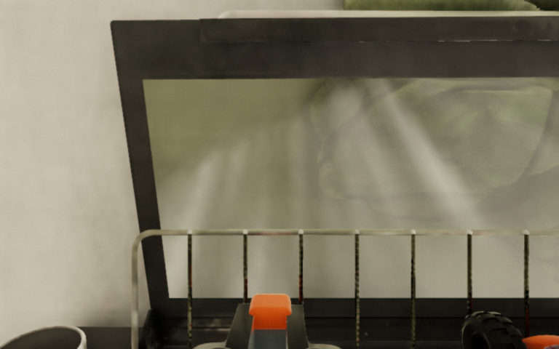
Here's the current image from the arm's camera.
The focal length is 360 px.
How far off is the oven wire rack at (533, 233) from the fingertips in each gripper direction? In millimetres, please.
111 millimeters to the right, 36 millimeters up and 10 millimeters forward.
